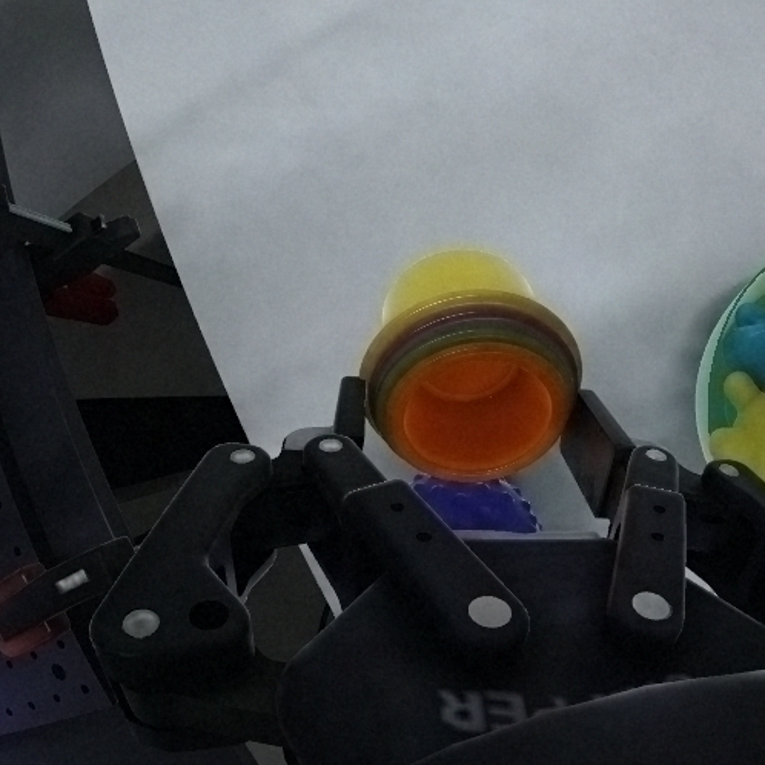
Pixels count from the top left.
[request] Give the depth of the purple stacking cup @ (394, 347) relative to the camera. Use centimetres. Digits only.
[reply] 14.9
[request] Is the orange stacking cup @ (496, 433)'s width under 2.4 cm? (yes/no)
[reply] no
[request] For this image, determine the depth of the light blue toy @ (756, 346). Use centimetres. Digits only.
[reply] 22.8
